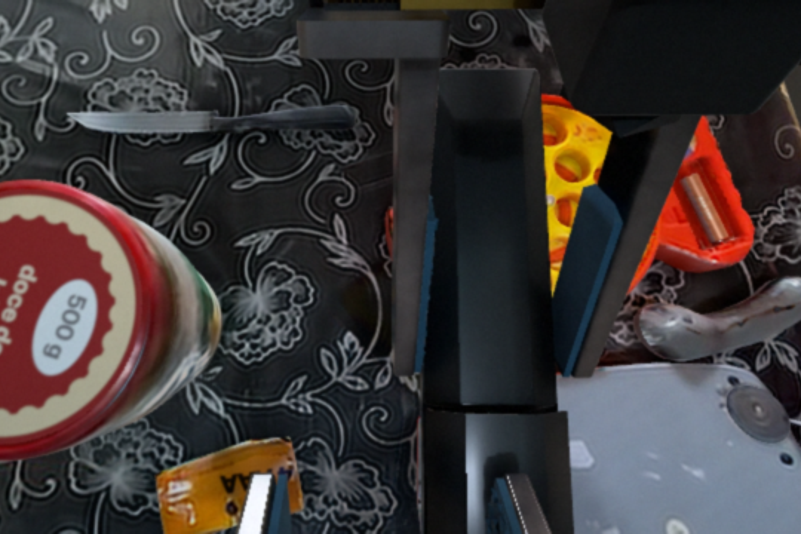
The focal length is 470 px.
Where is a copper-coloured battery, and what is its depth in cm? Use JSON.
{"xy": [696, 195], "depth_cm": 29.0}
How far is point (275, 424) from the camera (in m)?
0.294
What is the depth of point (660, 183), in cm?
10.6
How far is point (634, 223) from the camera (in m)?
0.112
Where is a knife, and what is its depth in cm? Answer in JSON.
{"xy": [324, 113], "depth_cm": 31.6}
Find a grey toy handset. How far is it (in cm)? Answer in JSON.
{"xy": [737, 331], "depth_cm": 27.1}
